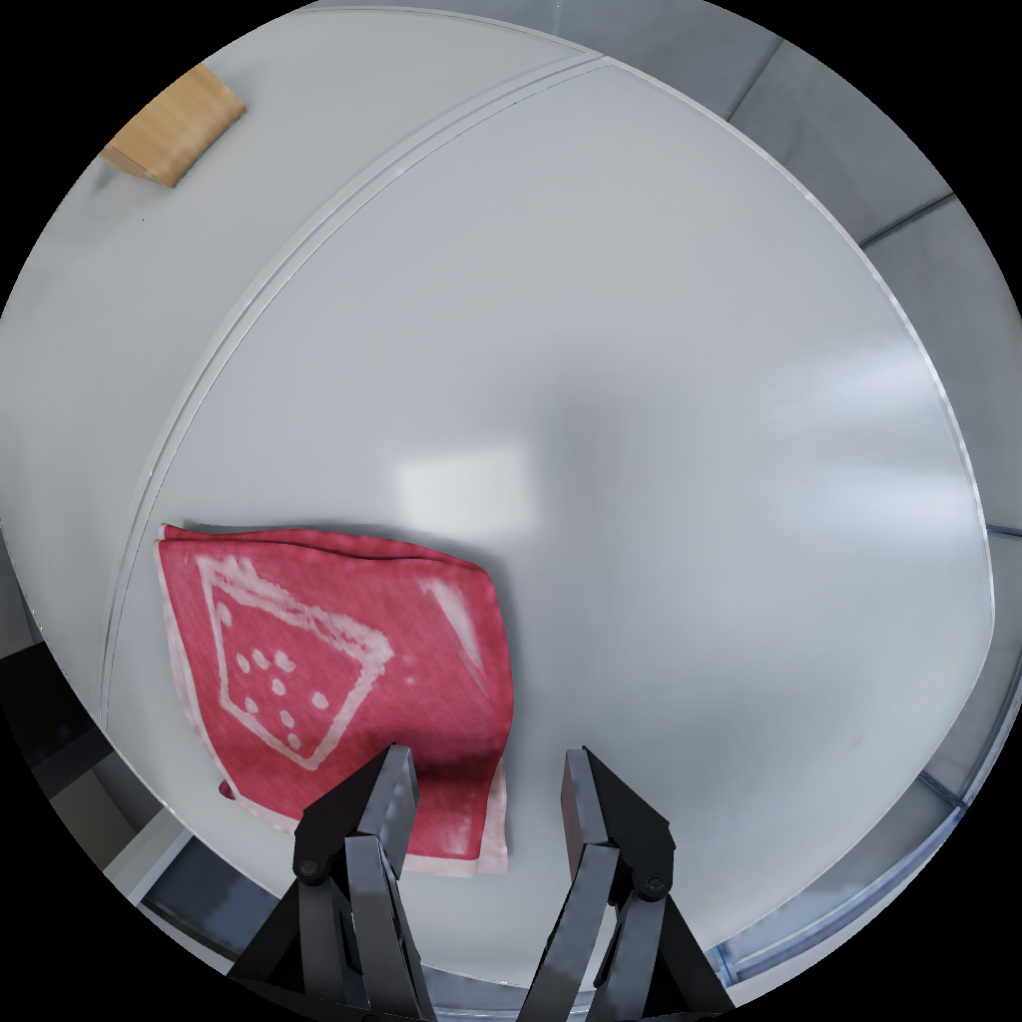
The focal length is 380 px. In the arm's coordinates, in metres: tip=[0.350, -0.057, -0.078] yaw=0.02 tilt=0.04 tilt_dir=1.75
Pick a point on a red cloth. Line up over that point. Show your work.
Red cloth: pixel (317, 646)
Where the gripper would land: (489, 759)
Offset right in the image ≈ -0.054 m
Offset up in the image ≈ 0.043 m
Image right, in the arm's axes = (cos(yaw), sin(yaw)) = (cos(0.02), sin(0.02)) = (1.000, 0.020)
Image up, in the arm's axes = (-sin(yaw), cos(yaw)) = (-0.020, 1.000)
Move = offset right × image right + offset up × image up = -0.054 × (1.000, 0.020) + 0.043 × (-0.020, 1.000) = (-0.055, 0.042) m
Goal = tip + move = (0.350, -0.057) + (-0.055, 0.042) = (0.295, -0.015) m
Distance to move = √((-0.055)² + 0.042²) = 0.069 m
Lined up before moving (within 0.02 m)? 0.069 ≥ 0.02, so no
